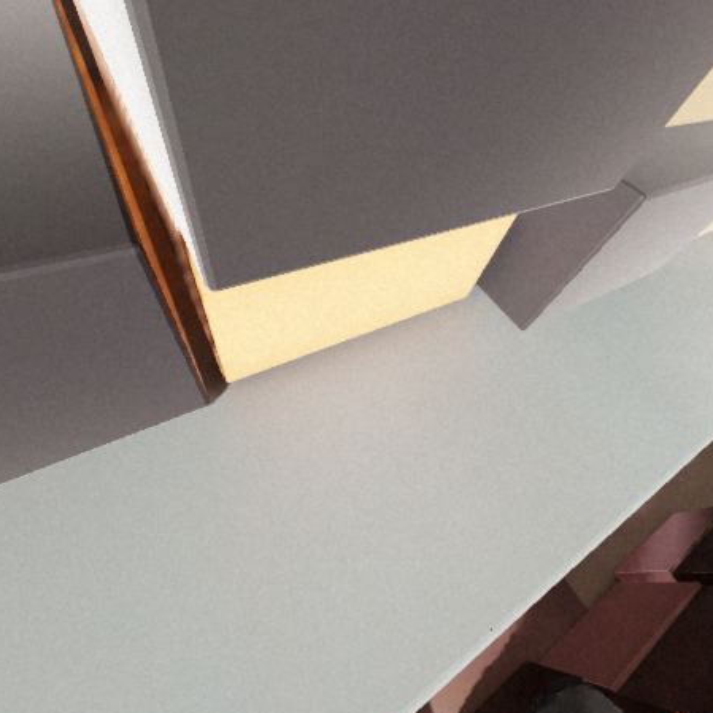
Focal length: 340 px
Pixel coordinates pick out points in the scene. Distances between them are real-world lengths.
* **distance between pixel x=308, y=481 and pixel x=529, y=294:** 12 centimeters
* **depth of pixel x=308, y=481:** 10 centimeters
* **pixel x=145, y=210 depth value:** 16 centimeters
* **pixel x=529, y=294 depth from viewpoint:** 15 centimeters
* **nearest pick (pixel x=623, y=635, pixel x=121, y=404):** Pixel x=121, y=404
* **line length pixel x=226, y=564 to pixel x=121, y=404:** 5 centimeters
